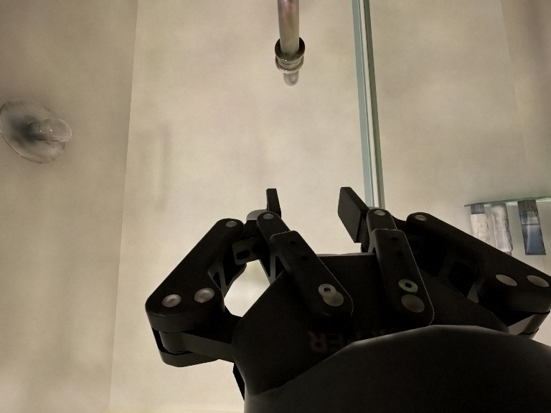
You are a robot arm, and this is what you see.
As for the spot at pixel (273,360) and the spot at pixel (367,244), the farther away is the spot at pixel (367,244).
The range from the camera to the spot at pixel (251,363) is sixty-three millimetres.
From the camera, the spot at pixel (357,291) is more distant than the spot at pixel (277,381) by twenty-six millimetres.
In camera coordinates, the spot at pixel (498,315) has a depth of eighty-two millimetres.
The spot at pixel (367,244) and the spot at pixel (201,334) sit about ninety-four millimetres from each other.
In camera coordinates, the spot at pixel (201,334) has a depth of seventy-six millimetres.
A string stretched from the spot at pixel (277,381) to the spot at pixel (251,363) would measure nine millimetres.
